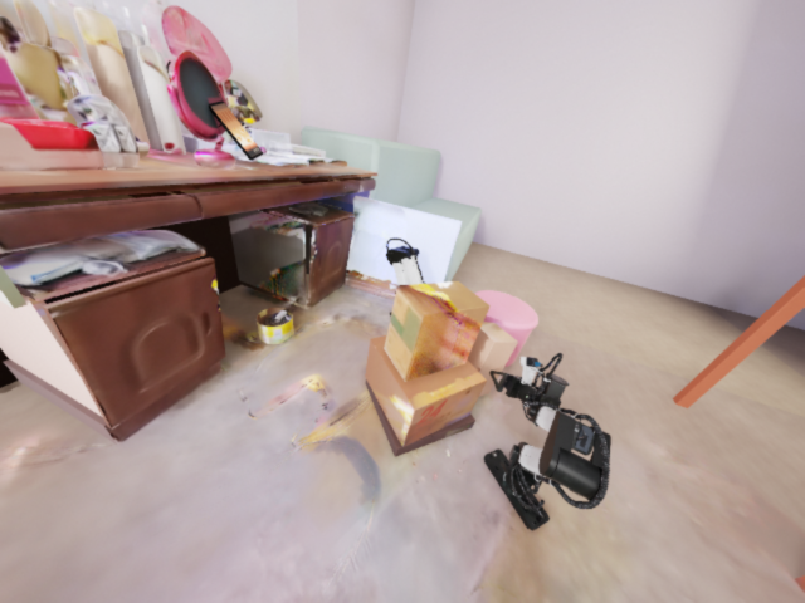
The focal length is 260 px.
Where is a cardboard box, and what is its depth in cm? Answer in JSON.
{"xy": [419, 346], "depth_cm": 66.8}
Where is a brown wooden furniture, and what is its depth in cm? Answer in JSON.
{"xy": [176, 337], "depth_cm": 70.3}
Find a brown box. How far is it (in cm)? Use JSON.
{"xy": [448, 387], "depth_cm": 75.7}
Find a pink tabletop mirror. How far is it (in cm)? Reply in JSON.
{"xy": [190, 84], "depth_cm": 69.0}
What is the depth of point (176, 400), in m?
0.82
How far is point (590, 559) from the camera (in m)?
0.65
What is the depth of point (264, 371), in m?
0.98
